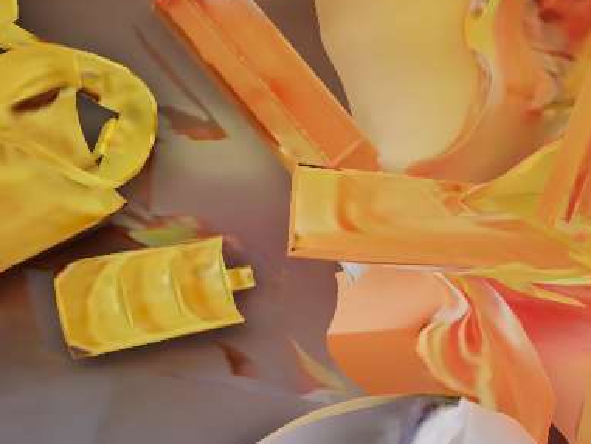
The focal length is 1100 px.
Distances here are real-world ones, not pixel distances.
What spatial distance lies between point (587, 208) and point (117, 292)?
0.564ft

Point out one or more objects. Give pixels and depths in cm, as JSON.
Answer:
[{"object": "small yellow cover", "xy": [117, 284], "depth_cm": 40.2}]

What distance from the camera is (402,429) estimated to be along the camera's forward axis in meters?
0.347

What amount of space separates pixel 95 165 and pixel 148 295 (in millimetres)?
52

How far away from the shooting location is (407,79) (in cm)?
42.3

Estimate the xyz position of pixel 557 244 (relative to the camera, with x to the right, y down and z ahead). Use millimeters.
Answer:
(95, 8, 400)

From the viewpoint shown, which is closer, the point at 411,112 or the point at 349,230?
the point at 349,230

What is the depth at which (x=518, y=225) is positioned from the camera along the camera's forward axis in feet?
1.311

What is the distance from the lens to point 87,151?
410 mm

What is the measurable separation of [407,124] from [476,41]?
2.08 inches

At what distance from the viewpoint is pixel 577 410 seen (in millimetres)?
432

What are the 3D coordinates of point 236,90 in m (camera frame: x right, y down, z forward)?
(-0.023, -0.052, 0.439)

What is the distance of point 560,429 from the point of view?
45.5 cm

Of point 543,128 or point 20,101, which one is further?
point 543,128

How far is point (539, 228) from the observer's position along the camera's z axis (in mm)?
401

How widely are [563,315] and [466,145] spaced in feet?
0.295

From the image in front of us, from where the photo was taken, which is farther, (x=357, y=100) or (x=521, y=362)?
(x=357, y=100)

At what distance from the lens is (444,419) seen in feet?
1.135
